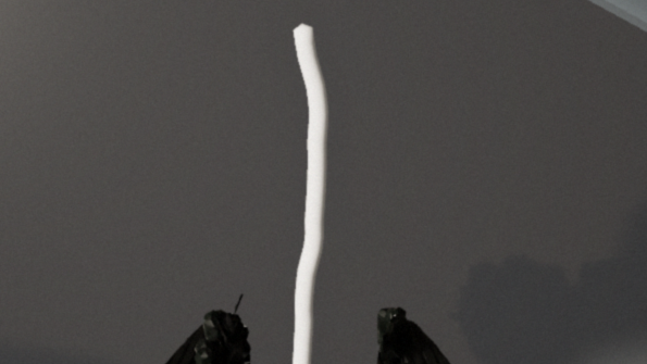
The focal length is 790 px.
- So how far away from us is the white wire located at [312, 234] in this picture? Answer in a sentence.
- The image puts the white wire located at [312, 234] at a depth of 4.8 inches.
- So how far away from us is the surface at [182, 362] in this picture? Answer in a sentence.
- The image puts the surface at [182, 362] at a depth of 3.2 inches.
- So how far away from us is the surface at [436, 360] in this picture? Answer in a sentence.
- The image puts the surface at [436, 360] at a depth of 3.3 inches.
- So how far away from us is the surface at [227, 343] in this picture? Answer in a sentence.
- The image puts the surface at [227, 343] at a depth of 3.4 inches.
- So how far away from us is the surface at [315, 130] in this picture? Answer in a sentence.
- The image puts the surface at [315, 130] at a depth of 4.7 inches.
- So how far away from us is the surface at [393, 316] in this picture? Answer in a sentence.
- The image puts the surface at [393, 316] at a depth of 3.5 inches.
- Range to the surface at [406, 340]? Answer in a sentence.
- The camera's distance to the surface at [406, 340] comes out to 3.5 inches.
